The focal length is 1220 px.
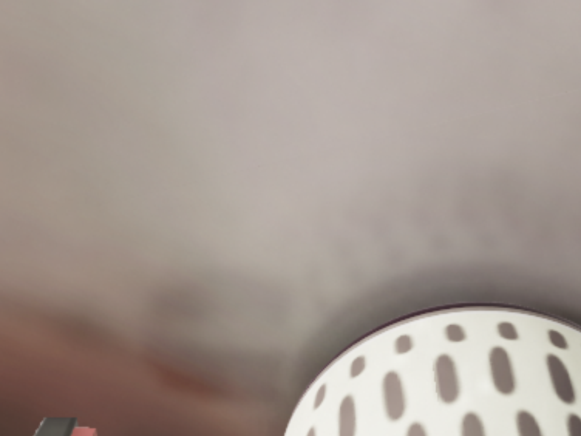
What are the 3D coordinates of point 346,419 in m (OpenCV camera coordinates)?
(0.013, 0.046, 0.274)

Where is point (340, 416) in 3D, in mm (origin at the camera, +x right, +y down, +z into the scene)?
(11, 46, 277)

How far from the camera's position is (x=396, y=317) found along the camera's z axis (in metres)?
0.304

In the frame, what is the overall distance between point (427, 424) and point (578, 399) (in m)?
0.035

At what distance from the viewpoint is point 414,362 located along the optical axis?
0.277 m

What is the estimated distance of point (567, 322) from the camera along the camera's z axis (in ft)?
0.976

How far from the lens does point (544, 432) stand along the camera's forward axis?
0.251 m

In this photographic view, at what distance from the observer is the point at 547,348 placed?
27.9cm

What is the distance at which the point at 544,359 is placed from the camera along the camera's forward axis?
0.274m

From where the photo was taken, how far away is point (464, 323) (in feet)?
0.943

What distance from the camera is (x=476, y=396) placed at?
0.261 metres

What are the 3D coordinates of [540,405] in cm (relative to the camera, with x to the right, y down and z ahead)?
(5.4, 4.1, 25.8)

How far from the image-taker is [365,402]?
27.4cm
